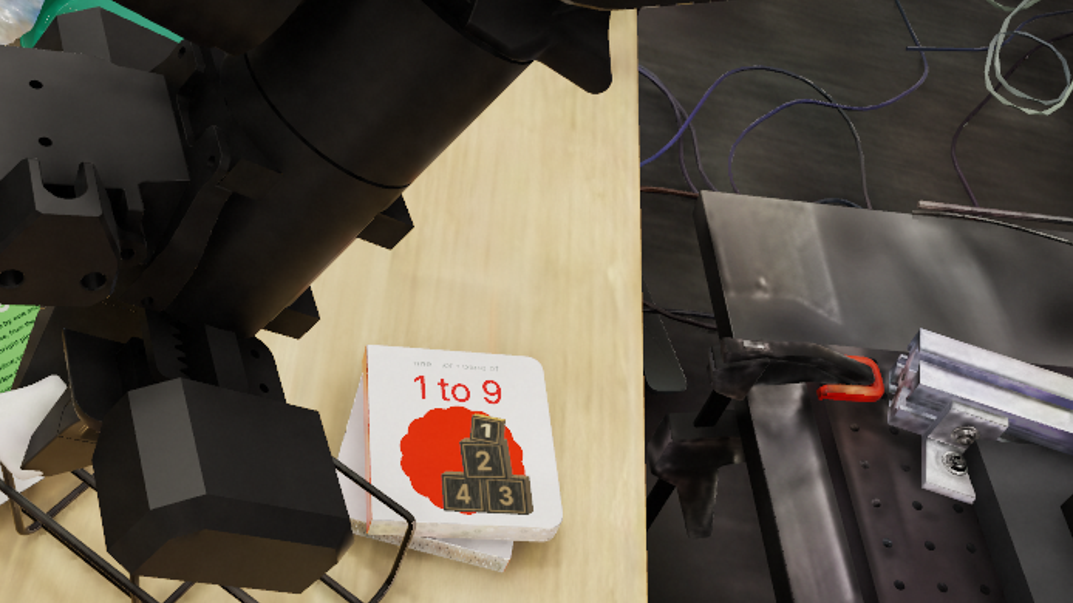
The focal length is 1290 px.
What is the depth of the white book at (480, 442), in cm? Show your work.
Physical size ≈ 9.1 cm
Opposite edges: (364, 442), (553, 442)
Size in the image = 553 - 364 = 189 px
Distance = focal length × physical size / size in the image = 1290 × 9.1 / 189 = 62.1 cm
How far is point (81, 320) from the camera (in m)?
0.389
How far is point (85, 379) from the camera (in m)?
0.334
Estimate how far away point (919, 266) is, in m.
0.870
